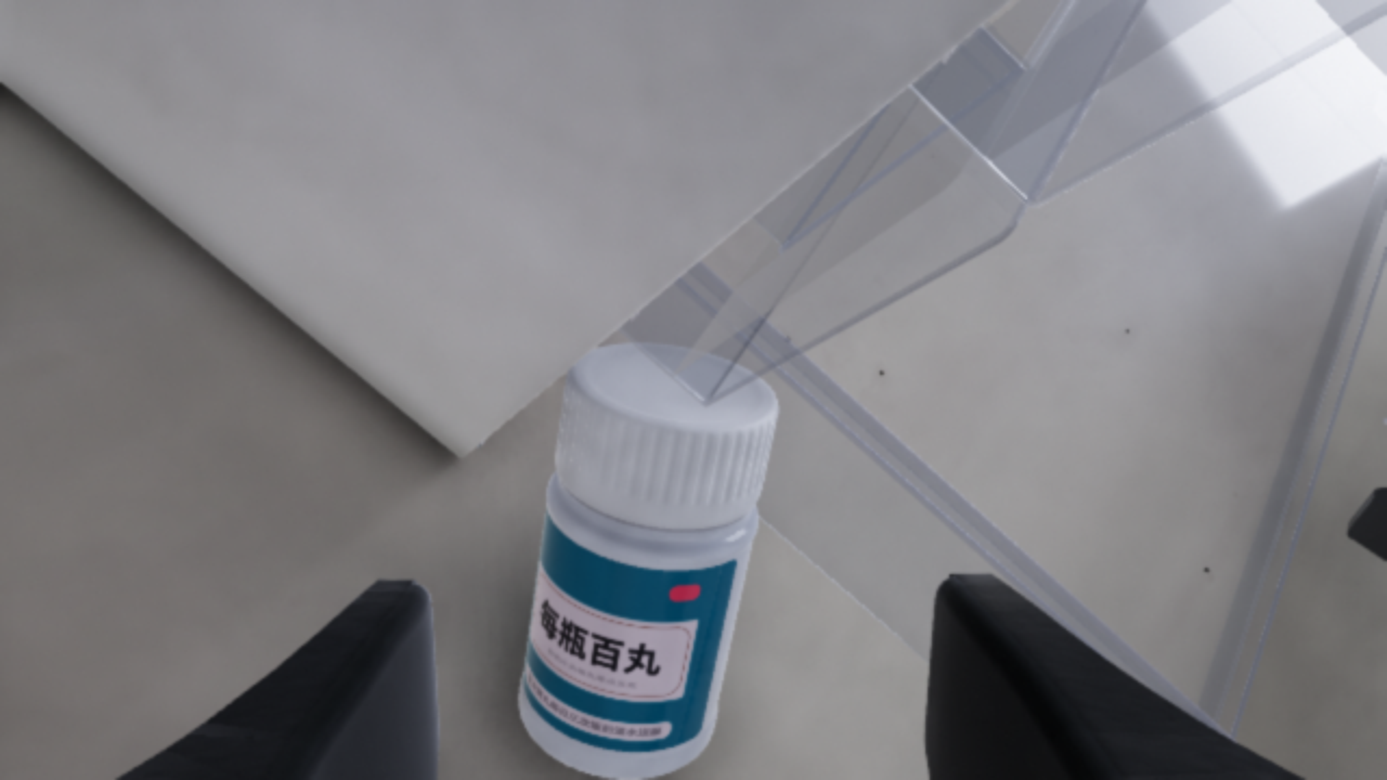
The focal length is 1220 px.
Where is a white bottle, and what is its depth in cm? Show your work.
Position in the image: (629, 646)
Opposite edges: (531, 615), (729, 649)
Apparent span = √((729 − 531)² + (649 − 615)²) = 201 px
Real span ≈ 3.5 cm
Distance from the camera = focal length × real span ÷ apparent span = 1220 × 3.5 ÷ 201 = 21.2 cm
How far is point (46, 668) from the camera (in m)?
0.202
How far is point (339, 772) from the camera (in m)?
0.091
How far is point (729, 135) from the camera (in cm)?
13.8
